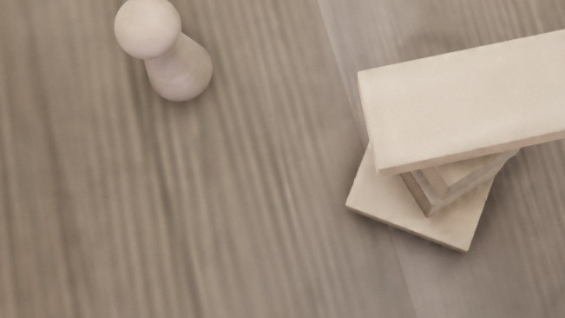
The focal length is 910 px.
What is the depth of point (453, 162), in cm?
26.1
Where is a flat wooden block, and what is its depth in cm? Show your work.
Pixel: (543, 82)
Endpoints: (463, 50), (485, 155)
Size in pixels = √((485 − 463)² + (155 − 50)²) = 107 px
Physical size ≈ 3.0 cm
Depth = focal length × physical size ÷ size in pixels = 910 × 3.0 ÷ 107 = 25.5 cm
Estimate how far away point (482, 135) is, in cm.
24.9
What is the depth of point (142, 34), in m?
0.28
